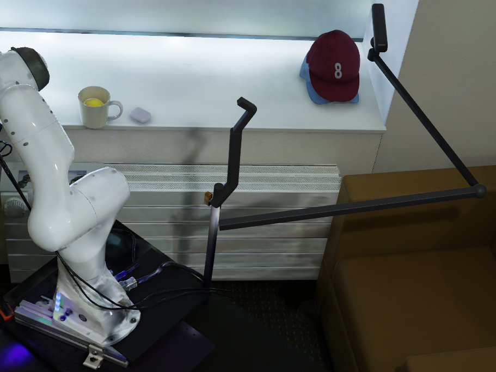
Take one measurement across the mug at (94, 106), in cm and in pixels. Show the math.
Real size ≈ 12.2 cm
Opposite edges: (79, 109), (121, 103)
Size in pixels = √((121 - 79)² + (109 - 103)²) = 42 px
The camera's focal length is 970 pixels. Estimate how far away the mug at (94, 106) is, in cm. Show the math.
Depth = focal length × real size / size in pixels = 970 × 12.2 / 42 = 281.8 cm
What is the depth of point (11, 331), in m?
2.374
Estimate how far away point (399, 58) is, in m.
2.841
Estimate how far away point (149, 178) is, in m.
2.963
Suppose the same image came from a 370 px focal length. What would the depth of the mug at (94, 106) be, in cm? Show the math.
Depth = focal length × real size / size in pixels = 370 × 12.2 / 42 = 107.5 cm
